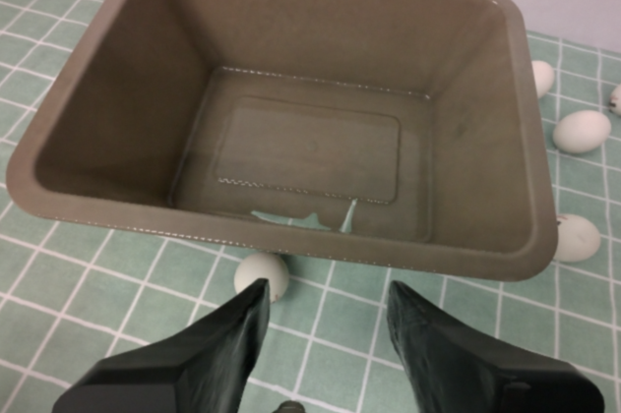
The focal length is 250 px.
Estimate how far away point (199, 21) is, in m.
0.234
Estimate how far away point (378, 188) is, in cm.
23.5
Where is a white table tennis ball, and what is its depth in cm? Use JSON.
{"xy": [583, 126], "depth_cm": 22.9}
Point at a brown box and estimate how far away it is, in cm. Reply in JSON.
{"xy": [434, 161], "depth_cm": 24.2}
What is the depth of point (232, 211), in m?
0.223
